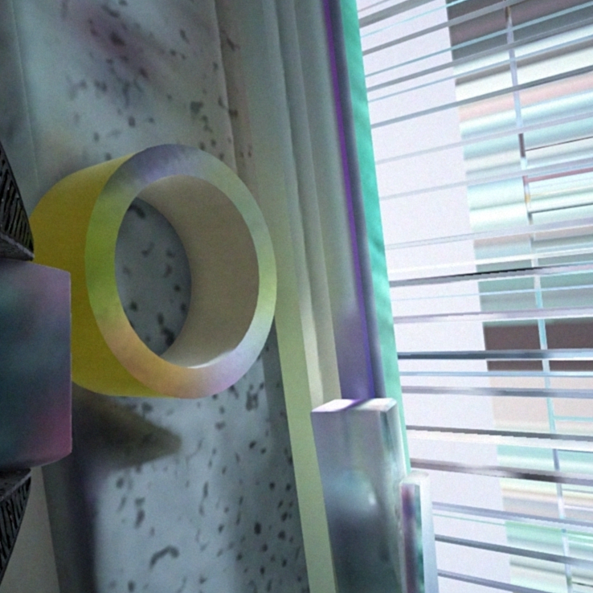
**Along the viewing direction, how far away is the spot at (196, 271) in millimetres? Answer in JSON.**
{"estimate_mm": 313}

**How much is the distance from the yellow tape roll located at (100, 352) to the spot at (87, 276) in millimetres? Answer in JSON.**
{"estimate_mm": 28}

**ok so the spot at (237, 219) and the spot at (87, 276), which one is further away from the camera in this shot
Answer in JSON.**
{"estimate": "spot at (237, 219)"}

